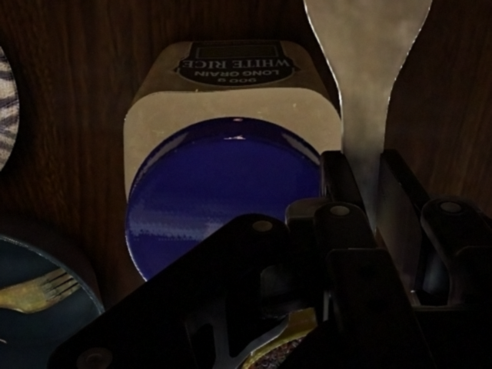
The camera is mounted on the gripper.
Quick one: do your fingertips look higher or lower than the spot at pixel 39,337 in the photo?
higher

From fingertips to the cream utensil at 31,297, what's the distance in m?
0.304 m

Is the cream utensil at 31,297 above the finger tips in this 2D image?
no

